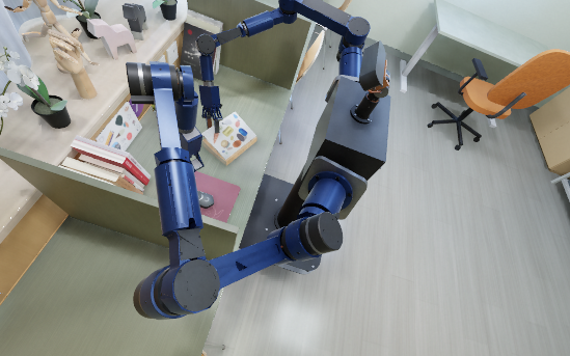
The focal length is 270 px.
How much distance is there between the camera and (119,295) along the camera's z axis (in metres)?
0.865

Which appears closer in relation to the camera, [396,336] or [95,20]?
[95,20]

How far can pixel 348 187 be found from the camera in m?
0.714

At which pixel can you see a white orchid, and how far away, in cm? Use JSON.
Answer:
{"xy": [20, 76], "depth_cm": 67.1}

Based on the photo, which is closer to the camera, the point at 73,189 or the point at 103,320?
the point at 73,189

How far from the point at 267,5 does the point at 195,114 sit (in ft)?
2.994

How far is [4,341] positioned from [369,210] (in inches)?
80.44

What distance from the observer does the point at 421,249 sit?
6.795ft

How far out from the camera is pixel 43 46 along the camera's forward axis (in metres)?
1.047

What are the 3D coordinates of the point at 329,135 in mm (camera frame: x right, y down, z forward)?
(124, -115, 727)

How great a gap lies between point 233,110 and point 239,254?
1.010 metres

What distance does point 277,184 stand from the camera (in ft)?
5.340

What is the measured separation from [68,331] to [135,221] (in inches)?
15.09

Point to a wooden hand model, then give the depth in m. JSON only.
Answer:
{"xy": [66, 50], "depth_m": 0.826}

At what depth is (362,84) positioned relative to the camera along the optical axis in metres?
0.634

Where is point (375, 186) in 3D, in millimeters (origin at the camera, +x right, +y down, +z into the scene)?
(790, 75, 2291)

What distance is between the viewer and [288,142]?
2310 millimetres

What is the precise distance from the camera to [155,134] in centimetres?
120.2

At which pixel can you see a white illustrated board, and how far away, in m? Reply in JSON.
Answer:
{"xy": [238, 129], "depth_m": 1.252}

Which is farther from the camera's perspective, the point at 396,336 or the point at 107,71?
the point at 396,336
